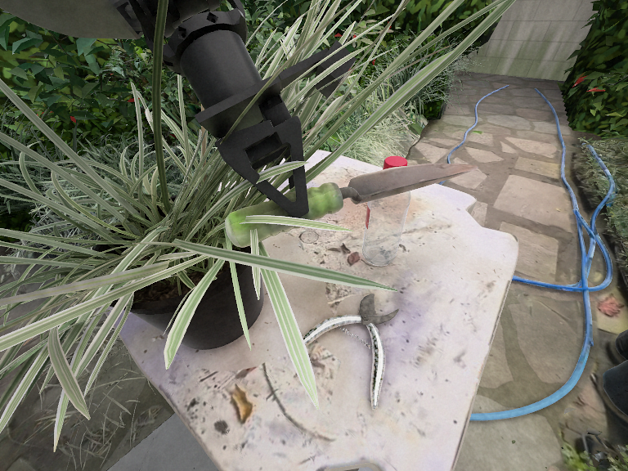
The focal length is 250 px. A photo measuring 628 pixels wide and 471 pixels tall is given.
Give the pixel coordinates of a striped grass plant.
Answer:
(218, 301)

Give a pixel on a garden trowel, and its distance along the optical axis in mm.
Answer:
(325, 194), 237 mm

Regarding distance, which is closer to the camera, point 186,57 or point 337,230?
point 337,230

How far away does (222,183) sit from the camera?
361 mm

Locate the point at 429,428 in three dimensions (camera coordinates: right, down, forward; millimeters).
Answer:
(134, 222, 293)

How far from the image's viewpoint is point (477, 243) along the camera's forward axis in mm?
494

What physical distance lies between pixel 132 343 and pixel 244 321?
0.348 m

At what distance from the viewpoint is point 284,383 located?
0.334m

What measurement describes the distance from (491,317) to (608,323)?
1.185m

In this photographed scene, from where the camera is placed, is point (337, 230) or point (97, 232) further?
point (97, 232)

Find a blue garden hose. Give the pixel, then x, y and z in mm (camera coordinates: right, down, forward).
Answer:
(580, 364), at (976, 471, 927)

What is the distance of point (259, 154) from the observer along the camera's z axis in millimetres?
205

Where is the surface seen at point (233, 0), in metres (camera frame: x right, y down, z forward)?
(-0.070, -0.204, 0.220)

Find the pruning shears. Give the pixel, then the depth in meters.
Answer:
(368, 321), 0.378 meters

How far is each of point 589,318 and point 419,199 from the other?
1.072 meters

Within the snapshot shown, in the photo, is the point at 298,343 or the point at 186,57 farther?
the point at 186,57

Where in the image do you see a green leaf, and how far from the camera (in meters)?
[51, 263], 0.245 meters

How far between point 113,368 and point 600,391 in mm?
1811

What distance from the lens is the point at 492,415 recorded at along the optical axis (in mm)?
830

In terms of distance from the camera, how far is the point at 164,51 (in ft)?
0.645

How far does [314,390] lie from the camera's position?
5.93 inches

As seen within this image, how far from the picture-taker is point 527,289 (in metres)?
1.180
